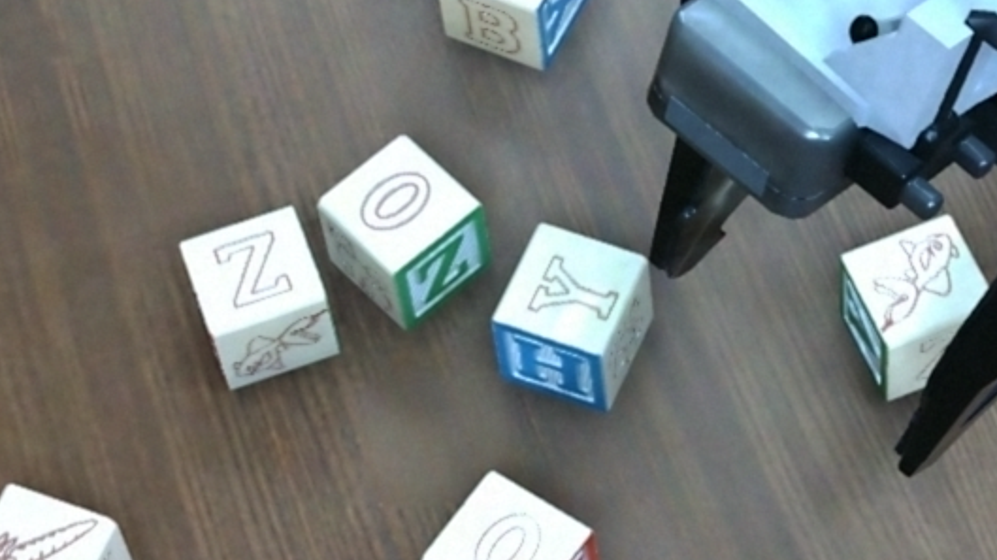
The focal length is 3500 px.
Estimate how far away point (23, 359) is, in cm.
90.1
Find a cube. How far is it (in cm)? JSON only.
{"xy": [545, 308], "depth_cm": 86.5}
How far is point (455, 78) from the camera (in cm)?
93.6
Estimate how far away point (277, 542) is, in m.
0.87
